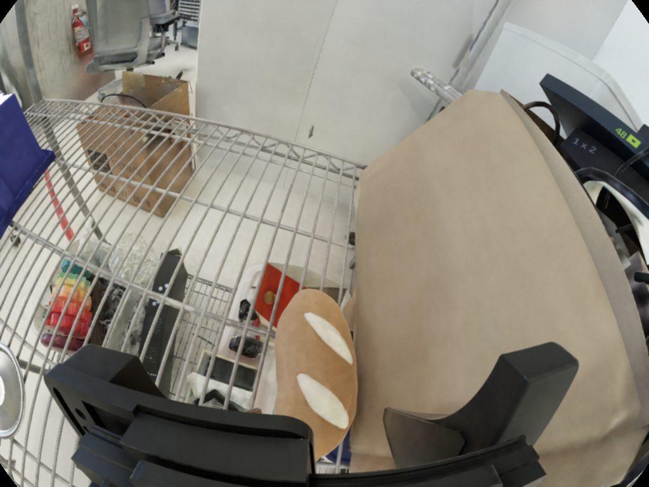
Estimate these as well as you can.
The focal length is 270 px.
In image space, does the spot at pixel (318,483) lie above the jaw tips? no
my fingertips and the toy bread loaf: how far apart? around 0.038 m
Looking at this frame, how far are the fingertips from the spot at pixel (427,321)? around 0.103 m
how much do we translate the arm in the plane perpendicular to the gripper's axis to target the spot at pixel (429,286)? 0.084 m to the right; 0.048 m up
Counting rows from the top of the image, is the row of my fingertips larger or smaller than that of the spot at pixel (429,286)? larger
